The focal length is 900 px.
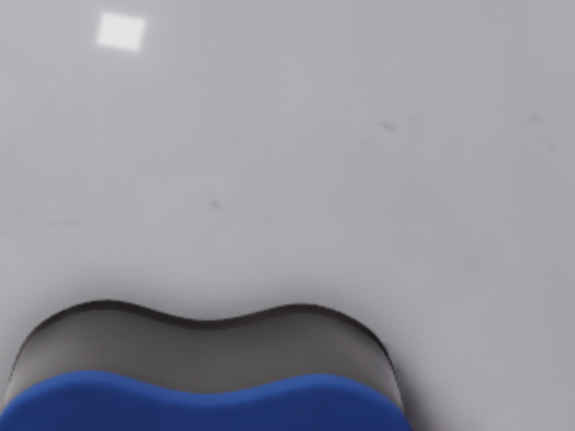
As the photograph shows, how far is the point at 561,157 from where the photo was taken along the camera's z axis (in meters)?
0.094

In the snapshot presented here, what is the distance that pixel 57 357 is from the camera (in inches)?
3.19

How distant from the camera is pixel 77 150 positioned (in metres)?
0.089

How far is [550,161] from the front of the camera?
94 mm

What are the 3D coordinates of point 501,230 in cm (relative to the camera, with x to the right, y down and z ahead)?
(2.2, 0.2, 9.5)

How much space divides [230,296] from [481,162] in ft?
0.096

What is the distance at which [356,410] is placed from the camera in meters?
0.079

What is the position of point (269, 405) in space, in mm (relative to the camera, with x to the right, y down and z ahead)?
(-2, 16, 78)

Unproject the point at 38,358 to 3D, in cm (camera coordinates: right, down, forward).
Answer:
(-2.4, 1.4, 8.3)

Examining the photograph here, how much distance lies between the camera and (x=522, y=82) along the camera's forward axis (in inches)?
3.64

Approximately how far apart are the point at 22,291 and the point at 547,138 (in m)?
0.056

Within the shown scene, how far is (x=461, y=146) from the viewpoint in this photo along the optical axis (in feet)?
0.305

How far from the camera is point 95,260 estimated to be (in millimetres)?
91

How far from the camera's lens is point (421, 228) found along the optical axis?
9.4 centimetres

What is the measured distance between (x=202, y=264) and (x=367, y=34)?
0.094 ft
